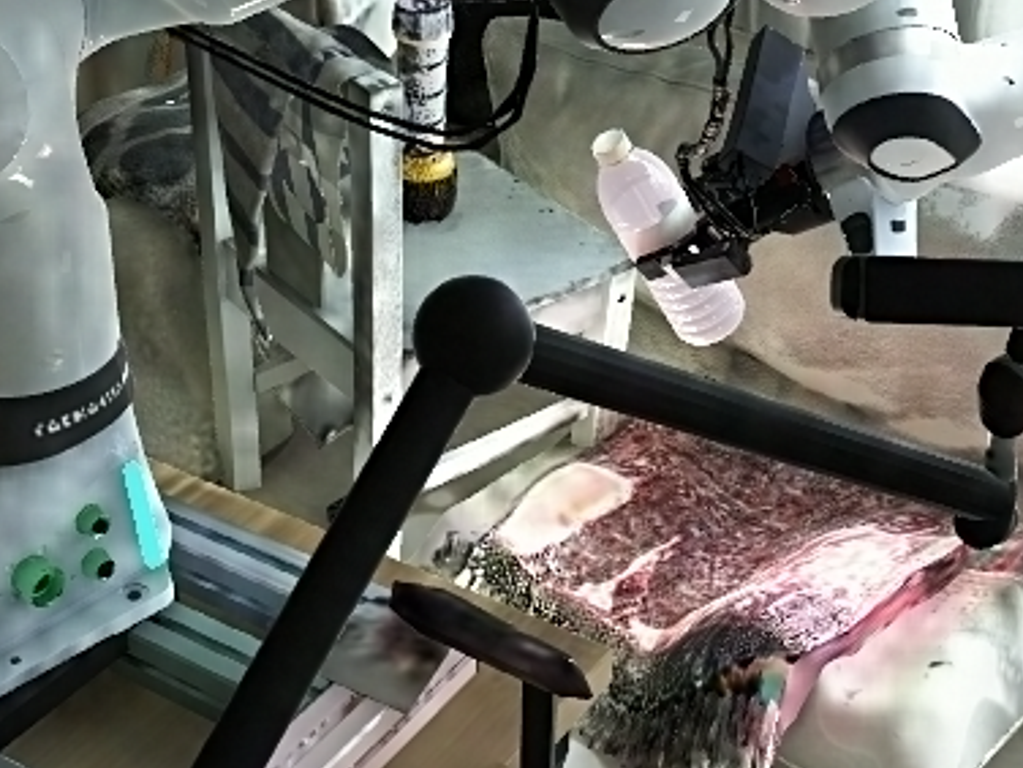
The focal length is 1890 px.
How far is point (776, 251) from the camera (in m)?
1.730
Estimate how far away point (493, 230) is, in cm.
168.2
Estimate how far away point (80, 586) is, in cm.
104.7
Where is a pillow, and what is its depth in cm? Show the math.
Location: (969, 684)
Edge pixels: (884, 629), (1011, 737)
Apparent size = sqrt((1011 - 884)**2 + (737 - 629)**2) = 167 px
Real size ~ 12.9 cm
Distance from the camera = focal length * real size / apparent size = 1890 * 12.9 / 167 = 146.0 cm
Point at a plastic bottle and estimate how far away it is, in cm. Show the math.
Location: (643, 221)
Edge pixels: (609, 222), (677, 182)
Apparent size = sqrt((677 - 609)**2 + (222 - 182)**2) = 79 px
Real size ~ 6.1 cm
Distance from the camera = focal length * real size / apparent size = 1890 * 6.1 / 79 = 145.9 cm
